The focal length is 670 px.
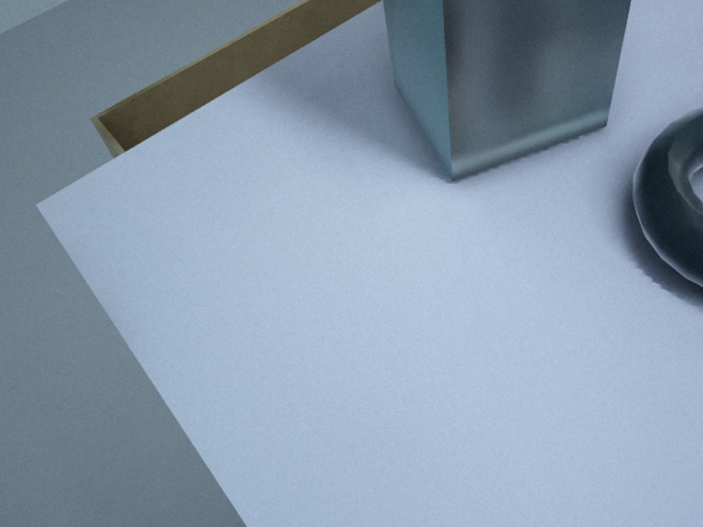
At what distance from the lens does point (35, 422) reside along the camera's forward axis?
1.535 meters

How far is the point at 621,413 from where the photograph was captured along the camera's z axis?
0.440 ft

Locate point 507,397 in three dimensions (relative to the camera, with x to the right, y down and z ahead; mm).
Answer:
(33, 28, 140)

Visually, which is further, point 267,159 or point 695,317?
point 267,159

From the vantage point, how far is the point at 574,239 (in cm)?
16.1

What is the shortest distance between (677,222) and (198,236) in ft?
0.381

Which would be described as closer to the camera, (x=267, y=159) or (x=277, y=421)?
(x=277, y=421)

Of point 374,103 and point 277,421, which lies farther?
point 374,103

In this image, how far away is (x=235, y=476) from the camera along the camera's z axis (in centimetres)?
13.8

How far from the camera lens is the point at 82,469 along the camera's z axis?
4.751ft

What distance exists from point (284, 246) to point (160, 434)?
1.412 m

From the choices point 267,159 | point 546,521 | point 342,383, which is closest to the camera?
point 546,521

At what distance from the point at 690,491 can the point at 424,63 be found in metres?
0.109

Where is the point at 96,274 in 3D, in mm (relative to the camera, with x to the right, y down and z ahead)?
(-67, 3, 177)

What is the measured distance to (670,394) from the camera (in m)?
0.135

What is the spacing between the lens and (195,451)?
4.712 feet

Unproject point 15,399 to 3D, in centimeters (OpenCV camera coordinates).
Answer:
(-79.4, 32.1, 157.9)

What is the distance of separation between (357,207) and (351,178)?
11 mm

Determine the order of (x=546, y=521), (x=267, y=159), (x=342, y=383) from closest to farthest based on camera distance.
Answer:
(x=546, y=521) → (x=342, y=383) → (x=267, y=159)

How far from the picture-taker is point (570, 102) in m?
0.169

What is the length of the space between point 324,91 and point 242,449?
115 millimetres

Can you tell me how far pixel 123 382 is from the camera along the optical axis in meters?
1.564
